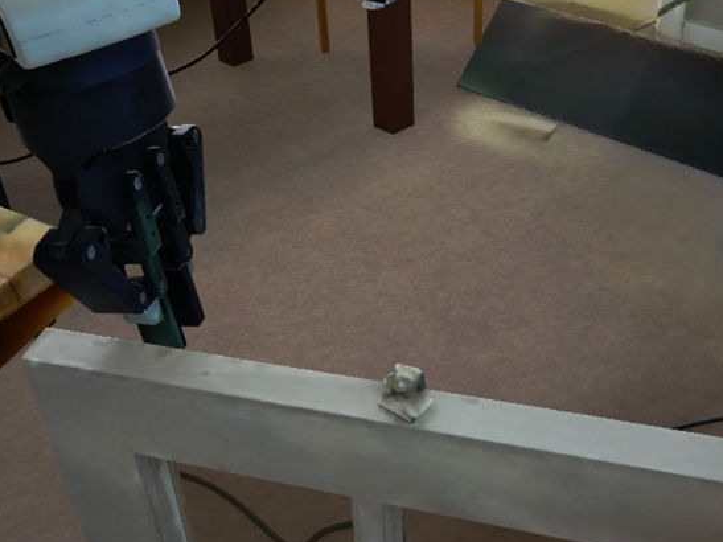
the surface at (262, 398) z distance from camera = 17 in
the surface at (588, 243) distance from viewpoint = 90 in
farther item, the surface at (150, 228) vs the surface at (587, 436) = the surface at (150, 228)
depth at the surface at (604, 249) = 89 in
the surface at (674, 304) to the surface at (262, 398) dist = 70 in
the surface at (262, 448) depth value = 18 in
